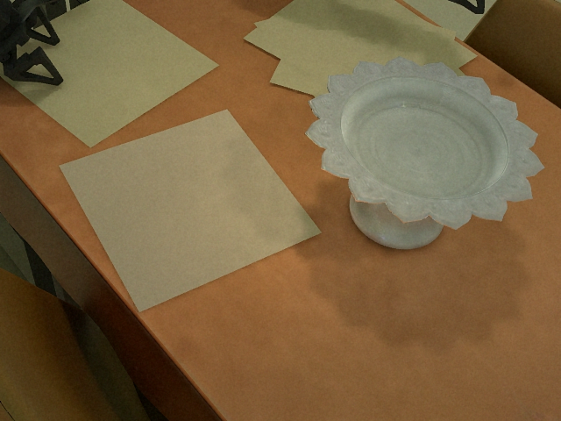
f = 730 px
how far away is the pedestal dish at <463, 153> from the camera in this shot
In metres, please. Roughly is fine.
0.99 meters.
Depth to the napkin at <165, 192>, please. In metres, please. Roughly is fine.
1.06 meters.
The spot at <210, 29> closer than the spot at <326, 255>? (Y/N)
N.
When you look at this picture and think about how far things are from the camera, which would you say is nearer, the spot at <40, 368> or the spot at <259, 28>?
The spot at <40, 368>.
